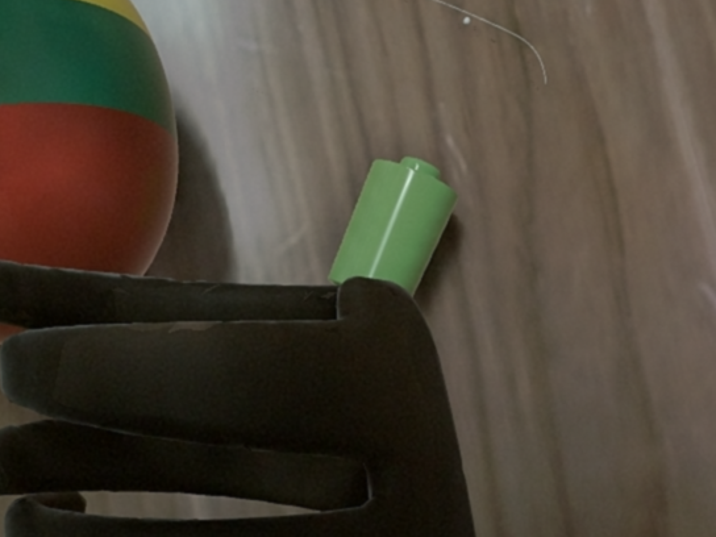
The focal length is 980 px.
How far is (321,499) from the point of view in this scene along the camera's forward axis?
0.273ft

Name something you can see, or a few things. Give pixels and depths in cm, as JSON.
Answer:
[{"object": "green marker cap", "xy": [420, 212], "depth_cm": 17.5}]

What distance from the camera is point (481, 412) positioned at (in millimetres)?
187

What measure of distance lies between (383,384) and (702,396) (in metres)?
0.137

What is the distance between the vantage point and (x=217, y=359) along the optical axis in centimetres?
6.2

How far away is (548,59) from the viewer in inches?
7.73

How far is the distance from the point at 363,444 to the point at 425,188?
114 mm

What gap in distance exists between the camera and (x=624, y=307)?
7.46 inches

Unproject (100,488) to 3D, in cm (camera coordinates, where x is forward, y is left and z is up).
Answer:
(7.9, 2.1, -1.8)

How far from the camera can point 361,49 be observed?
0.645 feet

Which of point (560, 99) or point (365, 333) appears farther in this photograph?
point (560, 99)

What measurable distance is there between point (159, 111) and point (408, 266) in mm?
51

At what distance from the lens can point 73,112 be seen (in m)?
0.142

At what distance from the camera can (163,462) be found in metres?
0.083

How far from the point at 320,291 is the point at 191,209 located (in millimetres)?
115

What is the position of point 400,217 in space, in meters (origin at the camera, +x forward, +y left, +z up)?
(0.175, -0.008, 0.009)

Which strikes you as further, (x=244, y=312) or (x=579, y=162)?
(x=579, y=162)

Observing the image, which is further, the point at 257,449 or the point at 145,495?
the point at 145,495
